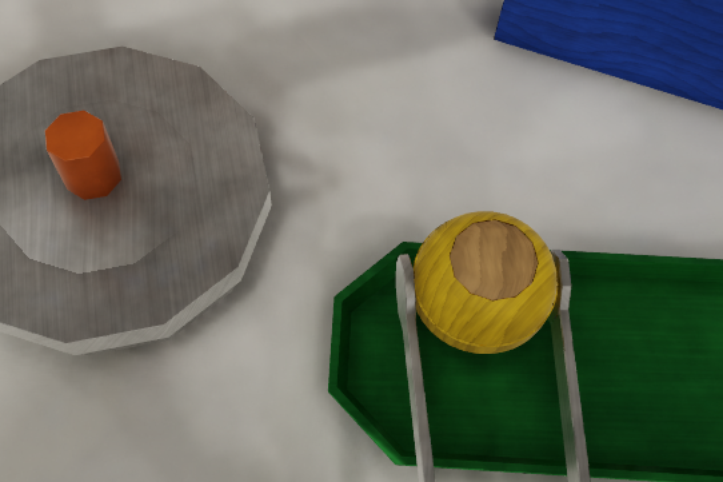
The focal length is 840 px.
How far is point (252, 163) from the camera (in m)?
0.26
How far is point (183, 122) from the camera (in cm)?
26.1
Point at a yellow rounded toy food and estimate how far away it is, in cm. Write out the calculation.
Position in the image: (471, 290)
Endpoints: (414, 282), (557, 282)
Size in the image = 557 - 414 = 143 px
Real size: about 3.4 cm
Distance = focal length * real size / size in the image = 840 * 3.4 / 143 = 20.0 cm
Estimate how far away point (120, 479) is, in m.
0.24
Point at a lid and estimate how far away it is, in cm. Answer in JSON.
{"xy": [51, 242], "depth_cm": 24.2}
